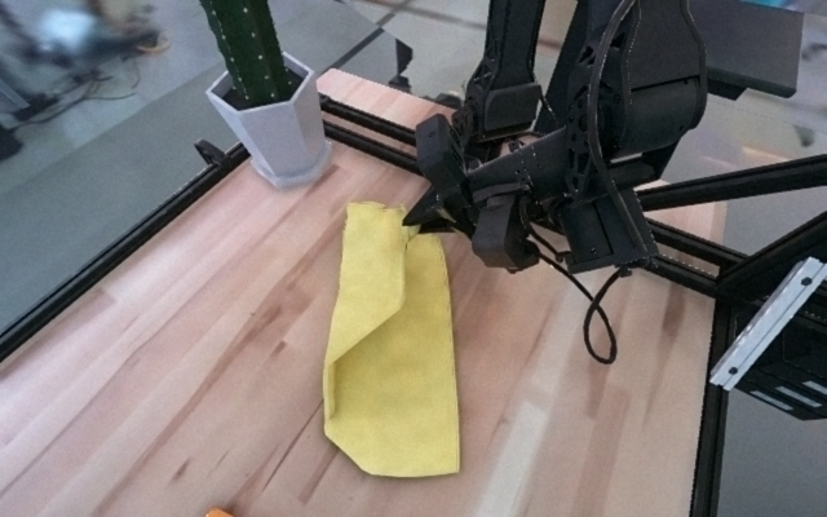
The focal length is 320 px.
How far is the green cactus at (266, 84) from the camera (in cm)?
43.9
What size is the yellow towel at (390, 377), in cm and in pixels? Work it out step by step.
Actual size ≈ 27.8 cm
Endpoints: (390, 209), (390, 475)
Size in pixels = 475 − 209 = 266 px
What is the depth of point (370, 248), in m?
0.363
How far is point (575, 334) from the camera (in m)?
0.392
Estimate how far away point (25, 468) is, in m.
0.329
